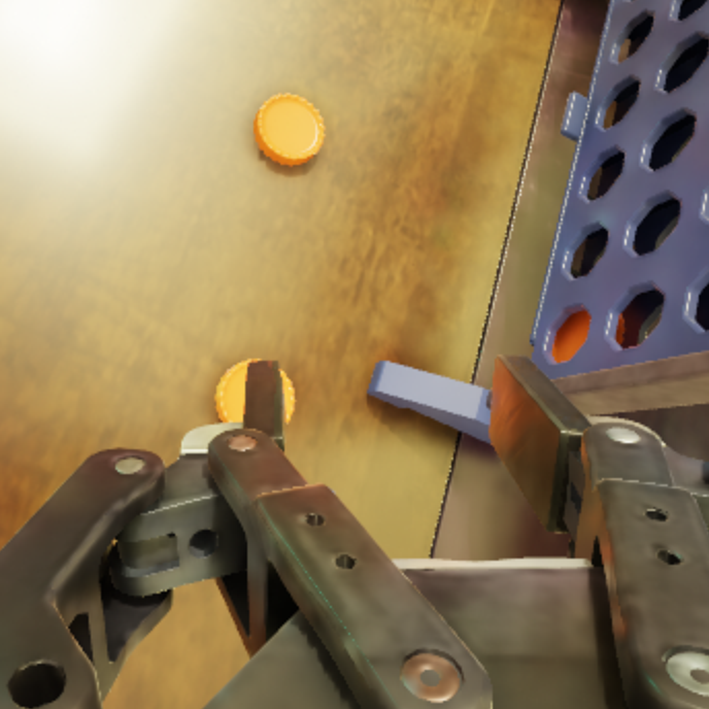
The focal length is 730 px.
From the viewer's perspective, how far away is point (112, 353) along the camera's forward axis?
10.83 inches

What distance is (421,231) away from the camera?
34.5 centimetres

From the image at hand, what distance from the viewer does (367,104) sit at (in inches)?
13.51

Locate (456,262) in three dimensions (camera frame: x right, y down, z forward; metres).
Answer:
(0.045, -0.044, 0.350)

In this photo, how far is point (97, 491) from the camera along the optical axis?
0.107 metres

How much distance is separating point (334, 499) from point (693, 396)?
0.551ft

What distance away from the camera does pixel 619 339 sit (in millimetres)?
271

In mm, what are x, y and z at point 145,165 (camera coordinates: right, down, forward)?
(-88, -79, 292)

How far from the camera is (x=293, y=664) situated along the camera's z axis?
0.082 meters

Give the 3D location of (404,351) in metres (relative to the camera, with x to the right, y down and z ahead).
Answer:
(0.020, -0.002, 0.331)

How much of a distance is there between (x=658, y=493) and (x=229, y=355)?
8.31 inches

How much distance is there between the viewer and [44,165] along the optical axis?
27.4cm

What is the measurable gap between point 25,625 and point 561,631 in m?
0.061

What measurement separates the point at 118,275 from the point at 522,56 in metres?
0.243

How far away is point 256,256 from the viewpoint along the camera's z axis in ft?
1.008

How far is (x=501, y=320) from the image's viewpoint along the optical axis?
356 millimetres

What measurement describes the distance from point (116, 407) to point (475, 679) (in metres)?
0.224
